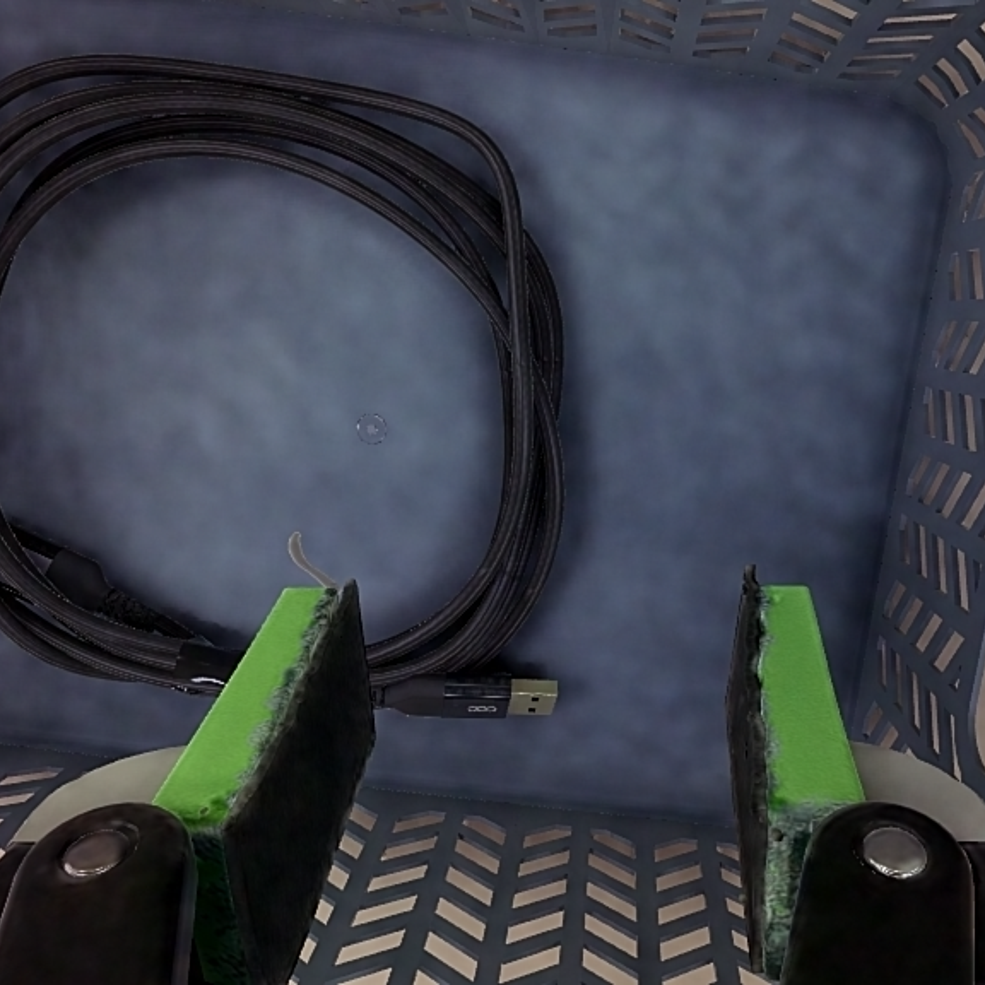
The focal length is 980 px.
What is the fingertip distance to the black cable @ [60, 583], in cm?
20.0
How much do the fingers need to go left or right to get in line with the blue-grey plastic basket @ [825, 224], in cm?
6.0 right
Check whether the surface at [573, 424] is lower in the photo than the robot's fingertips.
No.
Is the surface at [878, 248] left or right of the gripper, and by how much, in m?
0.074 right
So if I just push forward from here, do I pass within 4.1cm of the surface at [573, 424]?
Yes.
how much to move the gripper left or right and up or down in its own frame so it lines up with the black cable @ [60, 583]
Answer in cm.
14.1 left, then 6.5 down
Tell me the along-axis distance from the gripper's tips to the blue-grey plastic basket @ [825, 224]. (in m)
0.159
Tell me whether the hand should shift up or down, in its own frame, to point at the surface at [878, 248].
up
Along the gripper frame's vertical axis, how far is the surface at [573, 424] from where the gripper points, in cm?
2.7 down
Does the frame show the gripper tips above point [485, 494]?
No.
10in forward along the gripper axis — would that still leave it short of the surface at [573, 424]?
No.
